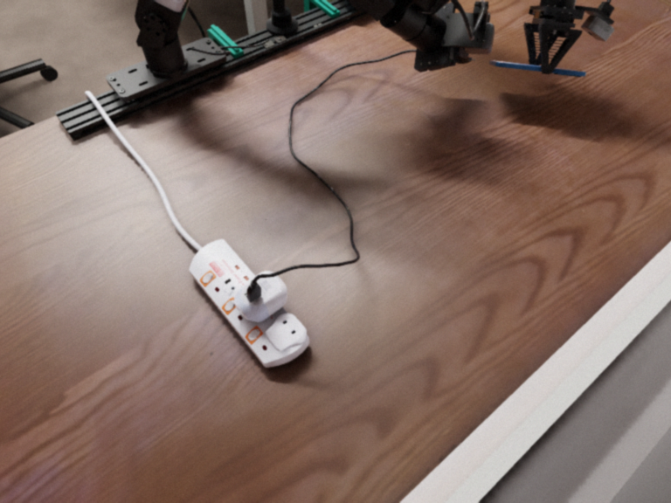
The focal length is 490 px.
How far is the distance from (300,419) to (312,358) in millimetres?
78

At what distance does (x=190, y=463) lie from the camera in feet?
1.878

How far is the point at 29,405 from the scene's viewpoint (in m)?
0.606

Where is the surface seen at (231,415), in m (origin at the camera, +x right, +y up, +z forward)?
(-0.125, -0.199, 0.602)

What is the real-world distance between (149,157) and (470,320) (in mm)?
573

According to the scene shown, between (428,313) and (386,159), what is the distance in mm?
292

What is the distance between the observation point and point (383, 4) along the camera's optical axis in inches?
27.60

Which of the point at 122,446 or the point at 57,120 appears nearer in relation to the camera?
the point at 122,446

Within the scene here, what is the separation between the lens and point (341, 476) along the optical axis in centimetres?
56.5

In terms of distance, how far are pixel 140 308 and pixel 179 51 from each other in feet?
1.474

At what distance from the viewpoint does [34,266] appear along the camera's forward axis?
70.9cm

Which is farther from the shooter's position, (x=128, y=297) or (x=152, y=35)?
(x=152, y=35)

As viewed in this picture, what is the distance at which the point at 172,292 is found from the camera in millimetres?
690

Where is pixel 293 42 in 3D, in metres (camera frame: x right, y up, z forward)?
(-0.084, 0.419, 0.987)

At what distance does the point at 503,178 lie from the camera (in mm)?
814

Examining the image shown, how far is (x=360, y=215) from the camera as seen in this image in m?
0.767

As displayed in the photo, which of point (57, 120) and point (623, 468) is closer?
point (623, 468)
